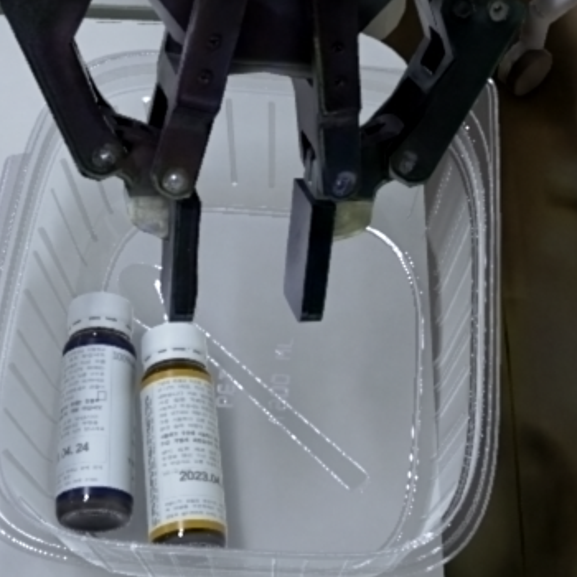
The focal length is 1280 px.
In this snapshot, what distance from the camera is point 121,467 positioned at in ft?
1.333

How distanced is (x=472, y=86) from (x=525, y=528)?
895 millimetres

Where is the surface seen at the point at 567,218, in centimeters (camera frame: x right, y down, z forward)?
(30.1, -7.6, 136.6)

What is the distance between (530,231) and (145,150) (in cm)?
105.8

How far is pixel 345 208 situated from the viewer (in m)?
0.360

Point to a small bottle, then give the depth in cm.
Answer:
(195, 462), 40.4 cm

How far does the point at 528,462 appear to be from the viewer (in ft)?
3.984

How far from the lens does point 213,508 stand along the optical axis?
399 mm

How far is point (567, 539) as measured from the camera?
117.3 centimetres

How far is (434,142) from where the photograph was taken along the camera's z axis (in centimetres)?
35.1

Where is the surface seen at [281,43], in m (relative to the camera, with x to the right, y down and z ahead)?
(-0.002, -0.063, 0.332)

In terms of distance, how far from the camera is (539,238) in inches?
53.22

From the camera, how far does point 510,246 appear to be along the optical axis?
134.6 centimetres
